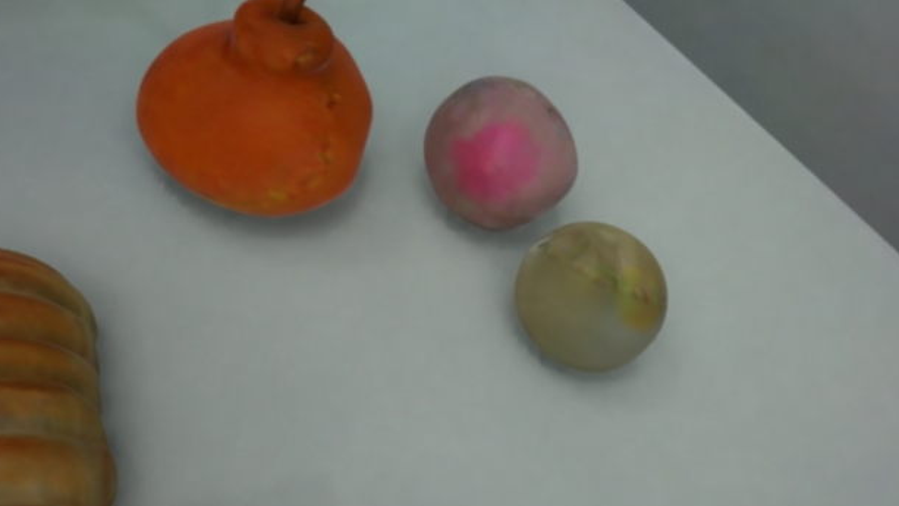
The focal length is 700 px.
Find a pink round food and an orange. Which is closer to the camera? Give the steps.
Pink round food: pixel (516, 175), depth ≈ 30.2 cm
Orange: pixel (292, 135), depth ≈ 26.5 cm
Depths: 26.5 < 30.2
Closer to the camera: orange
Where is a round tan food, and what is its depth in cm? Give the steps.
Position in the image: (588, 270)
Edges: (536, 242), (645, 350)
Apparent size = √((645 − 536)² + (350 − 242)²) = 153 px
True size ≈ 6.7 cm
Distance = focal length × true size ÷ apparent size = 700 × 6.7 ÷ 153 = 30.7 cm
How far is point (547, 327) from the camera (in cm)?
29.4
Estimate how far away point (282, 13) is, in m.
0.251
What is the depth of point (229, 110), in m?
0.256
